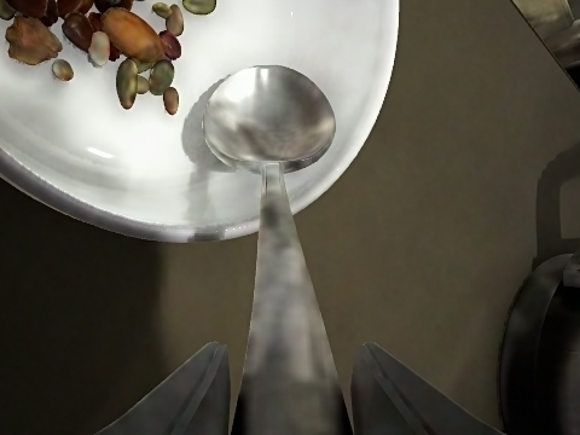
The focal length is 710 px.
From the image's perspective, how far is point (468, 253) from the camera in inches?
14.61

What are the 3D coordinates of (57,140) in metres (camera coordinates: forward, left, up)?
(0.208, 0.068, 0.023)

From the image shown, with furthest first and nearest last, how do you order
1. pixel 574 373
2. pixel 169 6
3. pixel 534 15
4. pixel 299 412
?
pixel 534 15
pixel 574 373
pixel 169 6
pixel 299 412

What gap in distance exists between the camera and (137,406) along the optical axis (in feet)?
0.218

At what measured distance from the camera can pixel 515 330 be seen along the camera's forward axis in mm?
379

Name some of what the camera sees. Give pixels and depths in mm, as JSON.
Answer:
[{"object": "green oval morsel", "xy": [129, 96], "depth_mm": 223}, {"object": "almond", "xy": [128, 32], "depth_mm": 223}, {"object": "silver spoon", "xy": [290, 108], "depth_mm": 227}]

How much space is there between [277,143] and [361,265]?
0.393 ft

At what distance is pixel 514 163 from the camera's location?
15.79 inches

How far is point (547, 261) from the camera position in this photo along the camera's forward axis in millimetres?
409

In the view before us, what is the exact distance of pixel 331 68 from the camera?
9.72 inches

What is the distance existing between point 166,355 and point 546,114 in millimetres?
282

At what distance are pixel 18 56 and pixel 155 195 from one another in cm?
5.6

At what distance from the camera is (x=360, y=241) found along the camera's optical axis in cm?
32.3

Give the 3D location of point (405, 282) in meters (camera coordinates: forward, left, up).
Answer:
(0.340, -0.055, -0.031)

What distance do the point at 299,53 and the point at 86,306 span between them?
4.56 inches

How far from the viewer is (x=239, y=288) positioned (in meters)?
0.280

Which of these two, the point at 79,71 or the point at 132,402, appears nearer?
the point at 79,71

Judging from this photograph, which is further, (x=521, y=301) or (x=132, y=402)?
(x=521, y=301)
